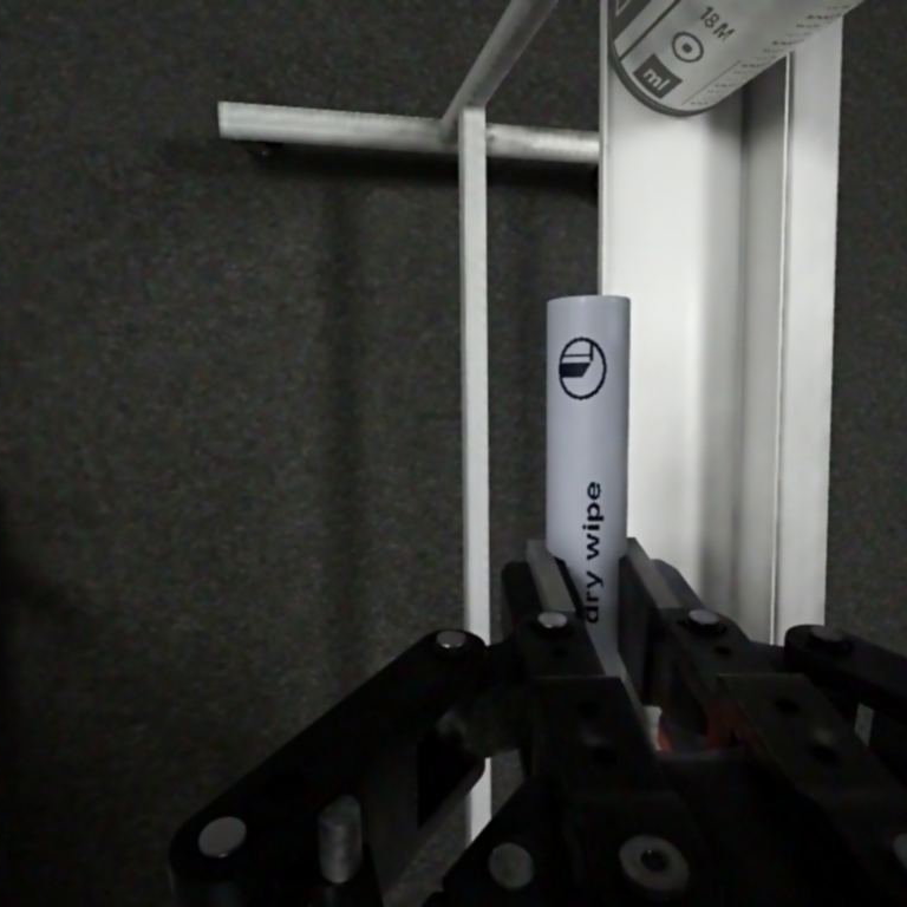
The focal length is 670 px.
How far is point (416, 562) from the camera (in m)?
0.95
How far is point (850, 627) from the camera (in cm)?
114.5
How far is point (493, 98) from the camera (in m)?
0.94
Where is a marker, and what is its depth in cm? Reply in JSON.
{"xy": [589, 385], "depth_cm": 14.7}
